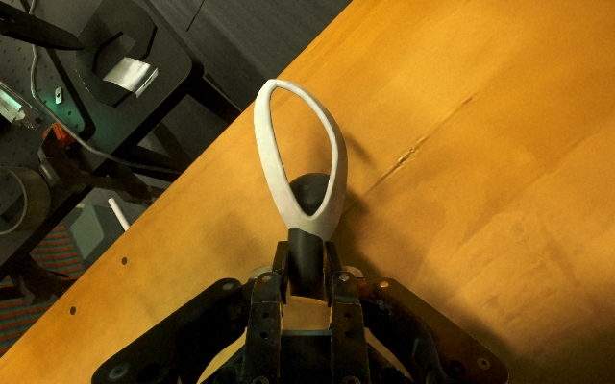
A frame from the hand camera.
is the tape roll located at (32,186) left of the jaws
(Y/N)
Y.
Along the tool's pointing axis, how far past the tip is the tape roll?
0.144 meters or so.
